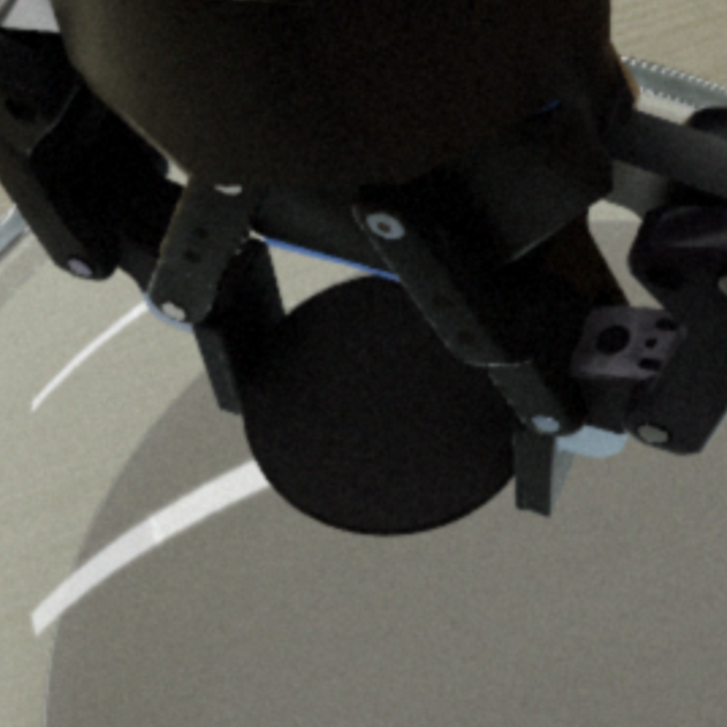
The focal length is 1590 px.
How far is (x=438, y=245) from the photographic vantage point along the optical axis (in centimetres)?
23.2

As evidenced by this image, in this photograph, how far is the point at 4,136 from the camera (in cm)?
26.1

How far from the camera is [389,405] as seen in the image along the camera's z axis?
1.007 feet

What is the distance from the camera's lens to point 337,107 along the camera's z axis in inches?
7.33

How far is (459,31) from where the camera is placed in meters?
0.184

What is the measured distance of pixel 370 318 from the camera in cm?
31.9

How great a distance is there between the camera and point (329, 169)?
0.197 metres

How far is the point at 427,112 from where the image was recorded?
0.191 meters
